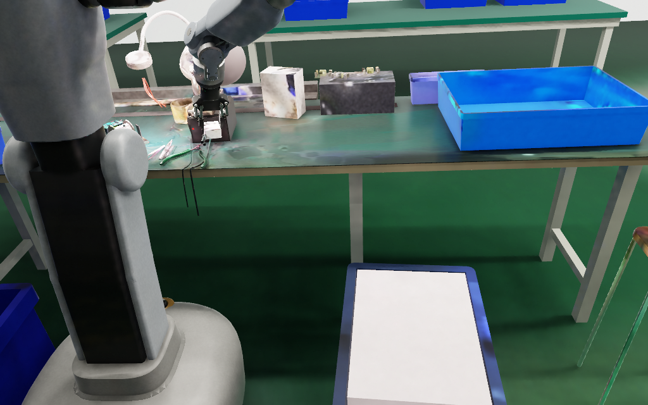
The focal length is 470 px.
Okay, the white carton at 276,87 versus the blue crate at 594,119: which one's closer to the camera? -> The blue crate is in front.
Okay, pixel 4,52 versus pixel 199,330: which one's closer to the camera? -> Pixel 4,52 is in front.
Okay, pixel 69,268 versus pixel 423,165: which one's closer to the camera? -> Pixel 69,268 is in front.
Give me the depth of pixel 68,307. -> About 1.133 m.
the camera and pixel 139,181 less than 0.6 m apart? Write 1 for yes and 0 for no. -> 0
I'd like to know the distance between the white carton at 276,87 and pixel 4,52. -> Roughly 0.800 m.
